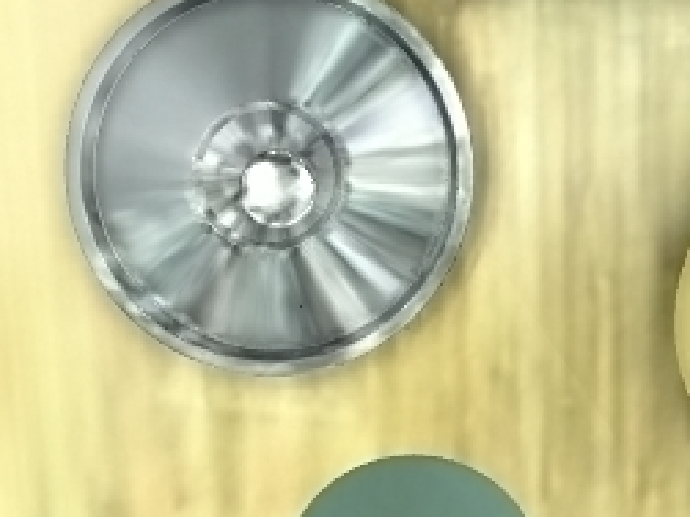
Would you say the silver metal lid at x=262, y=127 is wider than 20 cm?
nope

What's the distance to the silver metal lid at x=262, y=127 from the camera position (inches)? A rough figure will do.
10 in

